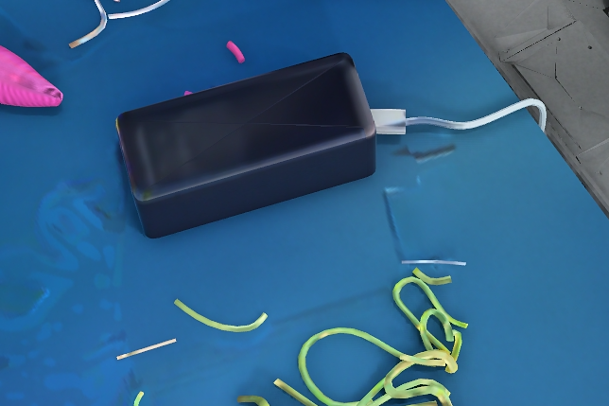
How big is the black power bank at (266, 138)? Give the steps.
Physical size ~ 13.1 cm
Edge pixels: (128, 178), (372, 108)
Size in pixels = sqrt((372 - 128)**2 + (178 - 108)**2) = 254 px
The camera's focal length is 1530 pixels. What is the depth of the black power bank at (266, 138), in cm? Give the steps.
Distance from the camera = focal length * physical size / size in pixels = 1530 * 13.1 / 254 = 78.9 cm
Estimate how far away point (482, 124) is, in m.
0.839
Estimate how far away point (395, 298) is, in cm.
79.1
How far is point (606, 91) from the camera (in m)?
1.437
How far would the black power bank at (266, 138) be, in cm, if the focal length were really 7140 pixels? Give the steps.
Distance from the camera = focal length * physical size / size in pixels = 7140 * 13.1 / 254 = 368.2 cm
